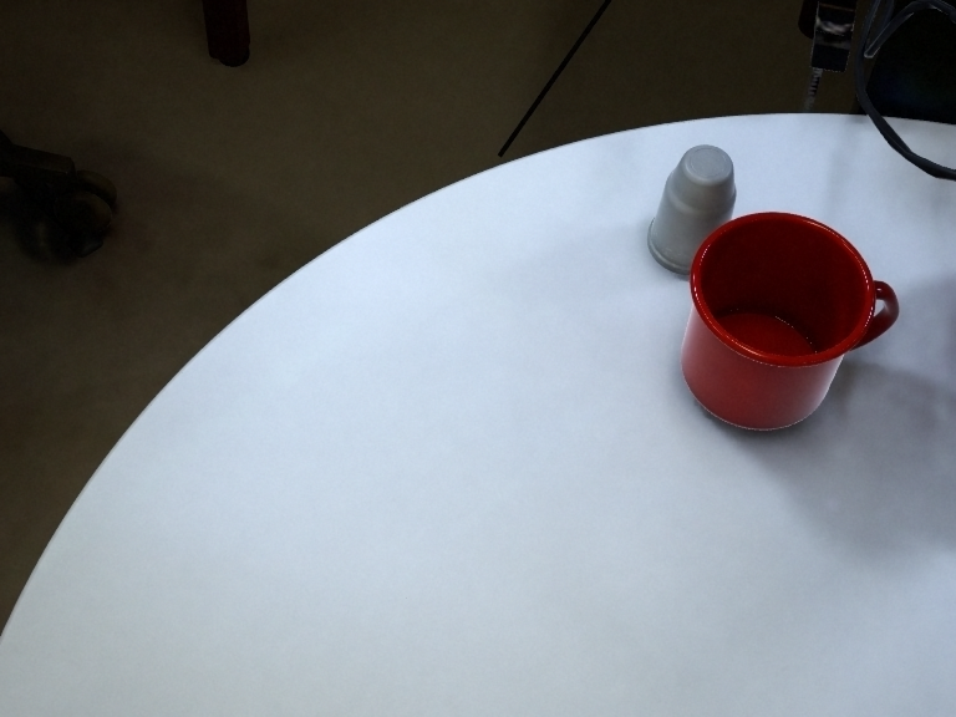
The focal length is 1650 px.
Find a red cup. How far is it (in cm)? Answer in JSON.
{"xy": [784, 352], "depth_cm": 88.8}
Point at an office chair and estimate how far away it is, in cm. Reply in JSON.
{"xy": [87, 214], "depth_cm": 177.0}
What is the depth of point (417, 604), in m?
0.805
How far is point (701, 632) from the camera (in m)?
0.804
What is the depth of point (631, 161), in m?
0.958
